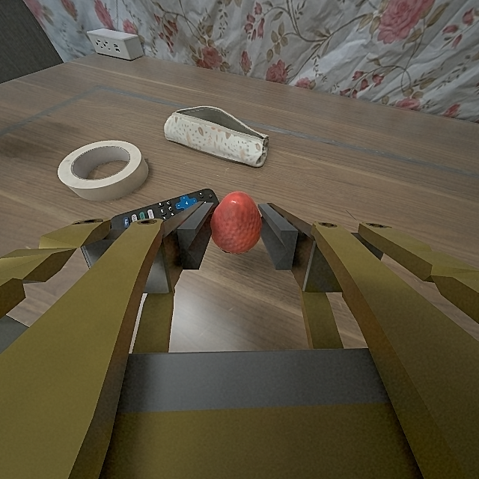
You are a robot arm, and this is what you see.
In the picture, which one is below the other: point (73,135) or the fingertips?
the fingertips

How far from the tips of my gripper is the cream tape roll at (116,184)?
20.2 cm

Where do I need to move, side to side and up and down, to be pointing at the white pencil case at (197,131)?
left by 6.4 cm / up by 10.3 cm

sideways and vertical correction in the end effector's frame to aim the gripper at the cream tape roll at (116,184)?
left by 16.8 cm / up by 1.9 cm

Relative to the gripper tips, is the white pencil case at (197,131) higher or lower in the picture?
higher

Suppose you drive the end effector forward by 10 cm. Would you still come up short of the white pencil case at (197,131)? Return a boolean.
true

